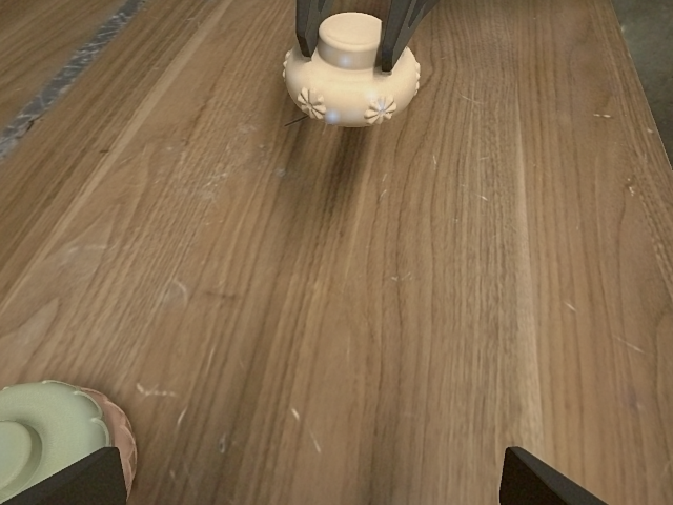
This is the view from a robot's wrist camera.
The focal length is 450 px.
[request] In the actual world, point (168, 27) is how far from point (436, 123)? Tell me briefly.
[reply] In the real scene, point (168, 27) and point (436, 123) are separated by 26.8 centimeters, point to point.
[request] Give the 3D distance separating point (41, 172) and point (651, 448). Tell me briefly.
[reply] The real-world distance between point (41, 172) and point (651, 448) is approximately 38.6 centimeters.
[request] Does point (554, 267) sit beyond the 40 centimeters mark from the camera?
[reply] No
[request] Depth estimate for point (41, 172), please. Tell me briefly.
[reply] Point (41, 172) is at a depth of 30.2 centimeters.
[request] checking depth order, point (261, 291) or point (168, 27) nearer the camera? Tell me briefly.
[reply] Of point (261, 291) and point (168, 27), the camera is closer to point (261, 291).
